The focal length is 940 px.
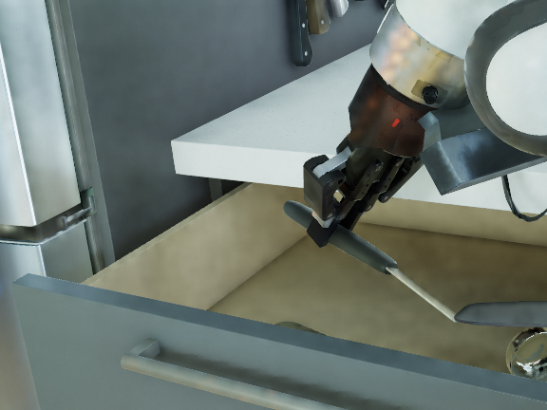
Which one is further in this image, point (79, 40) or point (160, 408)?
point (79, 40)

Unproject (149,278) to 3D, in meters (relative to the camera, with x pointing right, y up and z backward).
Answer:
(-0.129, -0.076, -0.975)

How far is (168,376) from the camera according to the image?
726mm

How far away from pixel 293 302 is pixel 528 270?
0.267 metres

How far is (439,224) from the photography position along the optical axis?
1193 millimetres

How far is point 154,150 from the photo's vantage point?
1.038 meters

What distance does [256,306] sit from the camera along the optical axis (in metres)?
1.063

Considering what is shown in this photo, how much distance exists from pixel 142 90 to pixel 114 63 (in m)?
0.053

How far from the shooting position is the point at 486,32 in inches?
22.42

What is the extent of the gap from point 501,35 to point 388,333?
477 mm

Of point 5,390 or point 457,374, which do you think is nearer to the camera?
point 457,374

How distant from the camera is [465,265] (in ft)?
3.616

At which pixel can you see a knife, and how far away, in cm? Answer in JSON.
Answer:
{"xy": [299, 13], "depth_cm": 121.2}

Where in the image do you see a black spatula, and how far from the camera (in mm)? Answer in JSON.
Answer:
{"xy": [486, 311], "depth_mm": 749}

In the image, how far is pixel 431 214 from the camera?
119.3 cm

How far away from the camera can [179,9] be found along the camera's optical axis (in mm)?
1046

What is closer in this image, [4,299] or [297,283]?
[4,299]

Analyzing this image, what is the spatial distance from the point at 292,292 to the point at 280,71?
1.013 ft

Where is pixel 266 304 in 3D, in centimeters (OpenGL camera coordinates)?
(-0.8, -11.2, -106.5)
